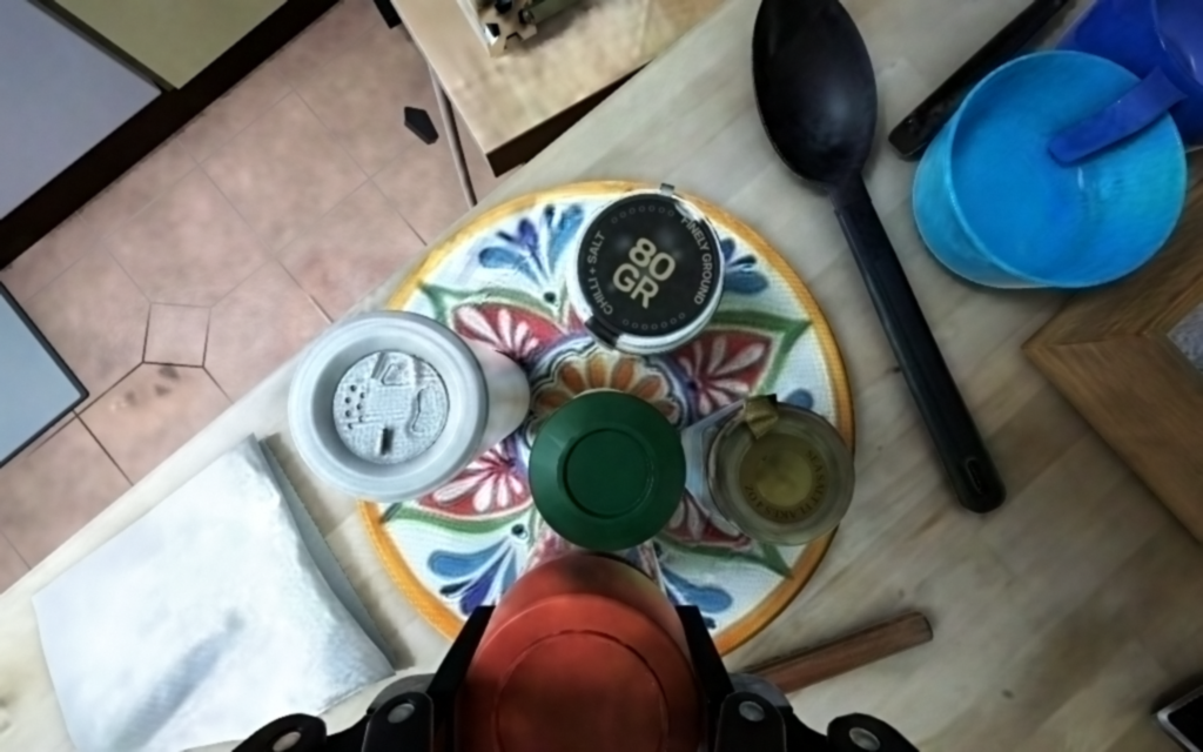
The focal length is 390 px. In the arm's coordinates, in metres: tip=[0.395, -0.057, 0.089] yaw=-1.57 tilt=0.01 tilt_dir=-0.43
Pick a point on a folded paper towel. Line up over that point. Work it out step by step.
Folded paper towel: at (234, 649)
Going straight down, the gripper lands at: (591, 536)
Offset right in the image ≈ -0.186 m
Offset up in the image ≈ -0.056 m
Image right, in the arm's axes = (cos(yaw), sin(yaw)) = (cos(-1.57), sin(-1.57)) = (0.001, -1.000)
Image up, in the arm's axes = (-sin(yaw), cos(yaw)) = (1.000, 0.001)
Move = offset right × image right + offset up × image up = -0.186 × (0.001, -1.000) + (-0.056) × (1.000, 0.001) = (-0.056, 0.186) m
Goal = tip + move = (0.395, -0.057) + (-0.056, 0.186) = (0.339, 0.129) m
Length of the move = √((-0.056)² + 0.186²) = 0.194 m
Lined up to begin with (within 0.02 m)? 0.194 ≥ 0.02, so no
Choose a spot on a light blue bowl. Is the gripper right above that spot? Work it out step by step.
Light blue bowl: at (986, 210)
Going straight down, the gripper lands at: (591, 536)
Offset right in the image ≈ 0.228 m
Offset up in the image ≈ 0.180 m
Image right, in the arm's axes = (cos(yaw), sin(yaw)) = (cos(-1.57), sin(-1.57)) = (0.001, -1.000)
Image up, in the arm's axes = (-sin(yaw), cos(yaw)) = (1.000, 0.001)
Move = offset right × image right + offset up × image up = 0.228 × (0.001, -1.000) + 0.180 × (1.000, 0.001) = (0.180, -0.228) m
Goal = tip + move = (0.395, -0.057) + (0.180, -0.228) = (0.575, -0.285) m
Length of the move = √(0.180² + (-0.228)²) = 0.290 m
Lined up (within 0.02 m)? 0.290 ≥ 0.02, so no
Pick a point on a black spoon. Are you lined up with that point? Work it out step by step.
Black spoon: at (820, 94)
Going straight down, the gripper lands at: (591, 536)
Offset right in the image ≈ 0.132 m
Offset up in the image ≈ 0.247 m
Image right, in the arm's axes = (cos(yaw), sin(yaw)) = (cos(-1.57), sin(-1.57)) = (0.001, -1.000)
Image up, in the arm's axes = (-sin(yaw), cos(yaw)) = (1.000, 0.001)
Move = offset right × image right + offset up × image up = 0.132 × (0.001, -1.000) + 0.247 × (1.000, 0.001) = (0.247, -0.132) m
Goal = tip + move = (0.395, -0.057) + (0.247, -0.132) = (0.642, -0.189) m
Length of the move = √(0.247² + (-0.132)²) = 0.280 m
Lined up (within 0.02 m)? 0.280 ≥ 0.02, so no
